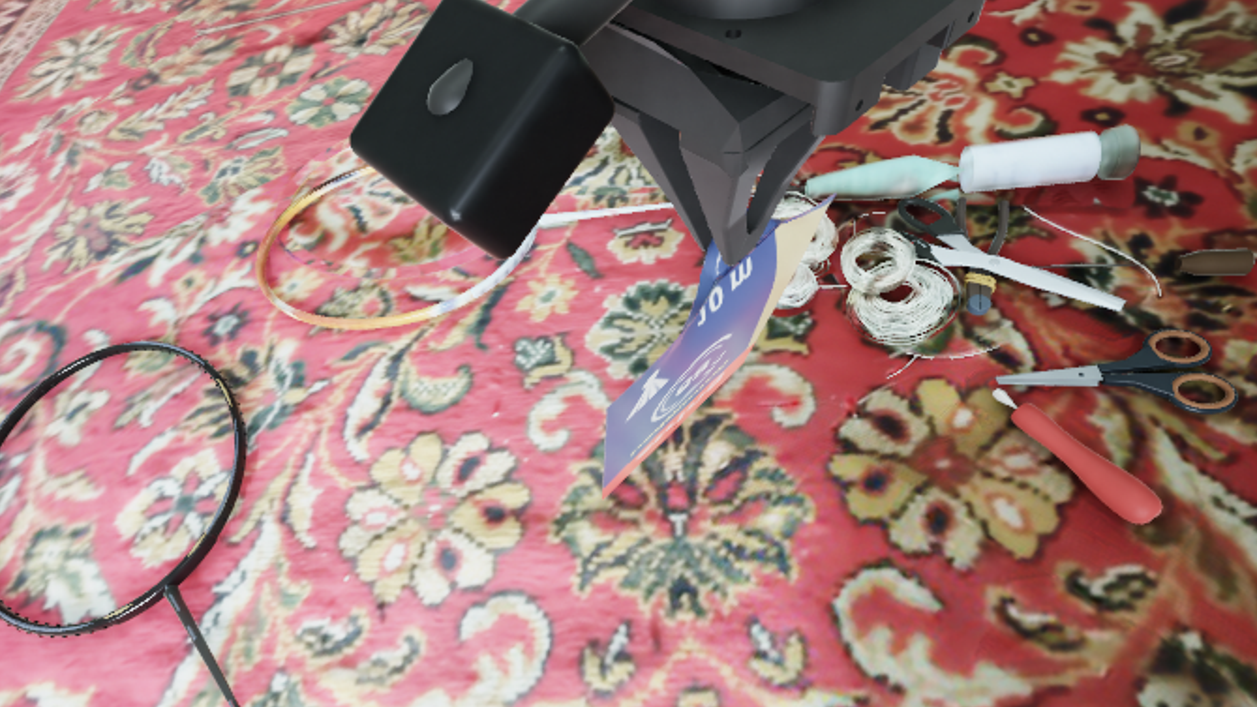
Estimate the distance that separates the small scissors at (1075, 377) and the black handled scissors at (1027, 276). I need it in cm. No need to be exact.
It's about 7 centimetres.
What width must the gripper clear to close on the white string coils at (863, 295), in cm? No need to be exact.
Something like 8 centimetres.
Where along the depth axis is the black handled scissors at (1027, 276), counting from the camera, in cm? No need to be exact.
Its depth is about 42 centimetres.
From where this photo was taken, how far away is the small scissors at (1075, 377), in cm? No need to be exact.
The depth is 39 centimetres.
Depth to the white string coils at (863, 295), please. I need it in cm. No need to be exact.
Somewhere near 44 centimetres.
Nearer to camera: the white cylinder at (1075, 149), or the blue string packet at (681, 389)?
The blue string packet, by the look of it.
